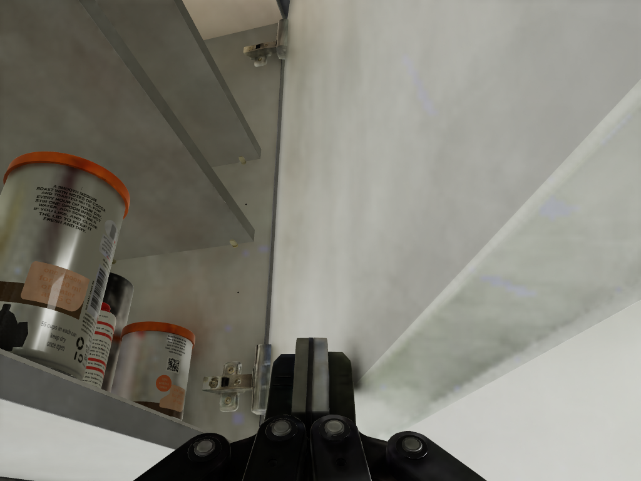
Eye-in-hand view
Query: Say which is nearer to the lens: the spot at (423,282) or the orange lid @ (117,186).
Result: The spot at (423,282).
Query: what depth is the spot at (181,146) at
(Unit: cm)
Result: 46.5 cm.
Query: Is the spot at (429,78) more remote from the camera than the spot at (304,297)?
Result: Nope.
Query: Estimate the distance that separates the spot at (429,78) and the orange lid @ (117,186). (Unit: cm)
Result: 26.0 cm.
